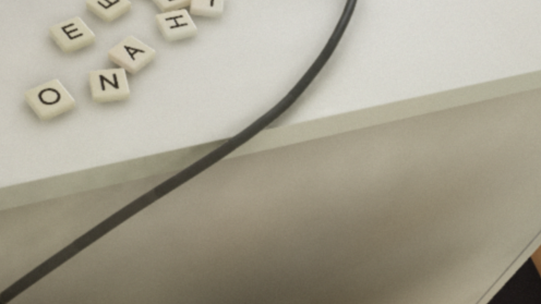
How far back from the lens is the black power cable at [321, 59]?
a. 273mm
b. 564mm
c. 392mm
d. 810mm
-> c.
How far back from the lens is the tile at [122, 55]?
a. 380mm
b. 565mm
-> a.
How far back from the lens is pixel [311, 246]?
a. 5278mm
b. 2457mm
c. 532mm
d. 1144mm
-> c.
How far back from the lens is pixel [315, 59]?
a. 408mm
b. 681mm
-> a.
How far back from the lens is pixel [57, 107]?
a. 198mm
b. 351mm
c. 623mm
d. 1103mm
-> b.
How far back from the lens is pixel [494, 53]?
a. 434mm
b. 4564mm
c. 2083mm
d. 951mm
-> a.
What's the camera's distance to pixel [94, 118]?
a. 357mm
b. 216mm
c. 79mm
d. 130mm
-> a.
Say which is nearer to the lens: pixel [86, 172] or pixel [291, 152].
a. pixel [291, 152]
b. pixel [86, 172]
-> b.
